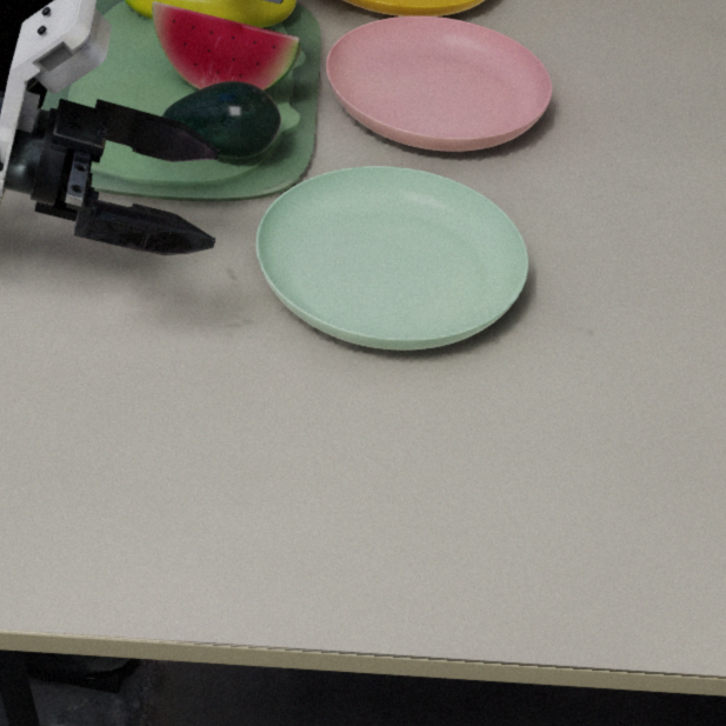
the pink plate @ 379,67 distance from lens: 106.8 cm
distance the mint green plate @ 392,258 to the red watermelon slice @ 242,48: 23.3 cm
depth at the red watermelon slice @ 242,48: 98.1 cm
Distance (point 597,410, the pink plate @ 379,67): 42.5 cm
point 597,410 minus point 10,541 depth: 10.4 cm
